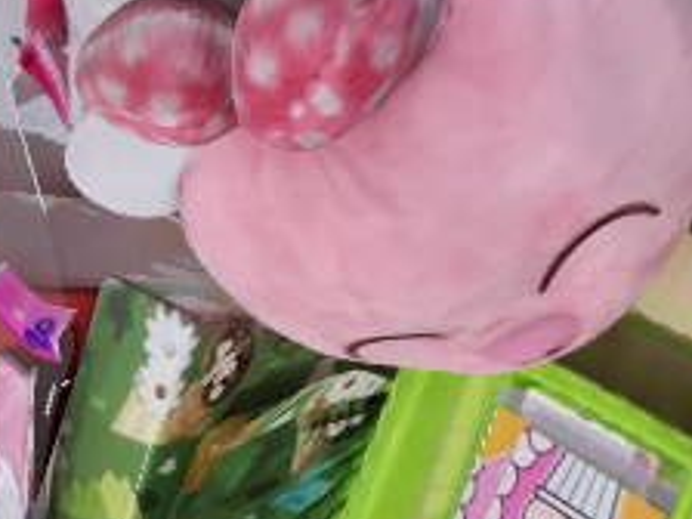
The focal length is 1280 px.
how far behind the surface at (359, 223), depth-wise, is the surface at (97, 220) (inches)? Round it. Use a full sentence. The surface at (97, 220) sits deeper in the scene than the surface at (359, 223), by 10 inches.
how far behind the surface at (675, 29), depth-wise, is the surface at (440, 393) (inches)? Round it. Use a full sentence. The surface at (440, 393) sits deeper in the scene than the surface at (675, 29), by 6 inches.
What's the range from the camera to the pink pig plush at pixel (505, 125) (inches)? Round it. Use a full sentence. In this image, the depth of the pink pig plush at pixel (505, 125) is roughly 16 inches.
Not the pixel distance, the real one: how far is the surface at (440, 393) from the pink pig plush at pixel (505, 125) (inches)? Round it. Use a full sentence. Measured in 3D, the distance from the surface at (440, 393) to the pink pig plush at pixel (505, 125) is 8 inches.
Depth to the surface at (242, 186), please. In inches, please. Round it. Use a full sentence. The camera is separated from the surface at (242, 186) by 17 inches.
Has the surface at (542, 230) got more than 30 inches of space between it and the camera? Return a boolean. false
